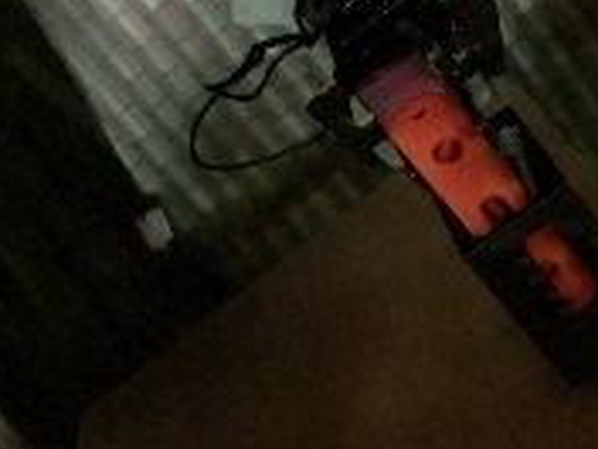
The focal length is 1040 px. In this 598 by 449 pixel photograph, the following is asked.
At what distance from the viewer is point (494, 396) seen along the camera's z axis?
2.411ft

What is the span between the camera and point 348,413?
838 millimetres

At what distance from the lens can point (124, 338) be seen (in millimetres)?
1330

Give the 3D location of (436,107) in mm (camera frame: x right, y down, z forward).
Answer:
(78, -66, 592)

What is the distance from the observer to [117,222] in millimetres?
1289

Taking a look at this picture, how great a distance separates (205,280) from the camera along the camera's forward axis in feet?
4.586

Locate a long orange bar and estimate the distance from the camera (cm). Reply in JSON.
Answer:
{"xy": [473, 185], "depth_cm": 62.1}

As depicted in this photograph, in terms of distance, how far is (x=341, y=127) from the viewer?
66.3 cm

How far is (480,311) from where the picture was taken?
818 millimetres

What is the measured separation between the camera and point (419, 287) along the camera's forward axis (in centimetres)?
90.2

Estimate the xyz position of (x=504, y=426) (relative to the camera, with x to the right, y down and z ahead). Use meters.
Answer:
(0.140, 0.138, 0.705)
